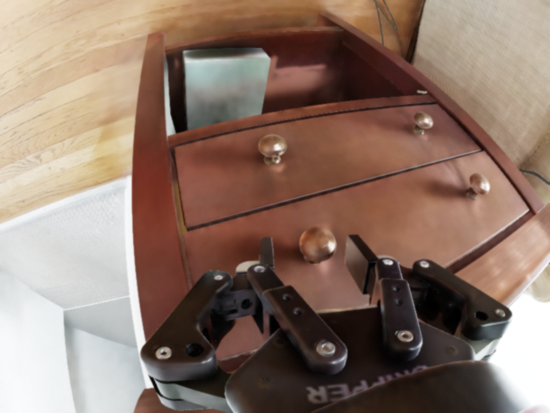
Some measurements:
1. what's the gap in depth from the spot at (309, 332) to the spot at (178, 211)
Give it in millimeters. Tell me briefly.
My estimate is 157 mm.
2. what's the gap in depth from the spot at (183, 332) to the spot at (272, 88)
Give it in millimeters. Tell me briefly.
My estimate is 490 mm.
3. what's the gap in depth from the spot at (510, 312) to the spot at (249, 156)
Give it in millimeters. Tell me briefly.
My estimate is 179 mm.
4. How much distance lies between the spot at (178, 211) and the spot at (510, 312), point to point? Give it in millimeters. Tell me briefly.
Looks like 243 mm.
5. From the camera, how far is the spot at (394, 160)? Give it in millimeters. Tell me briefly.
It's roughly 257 mm from the lens.
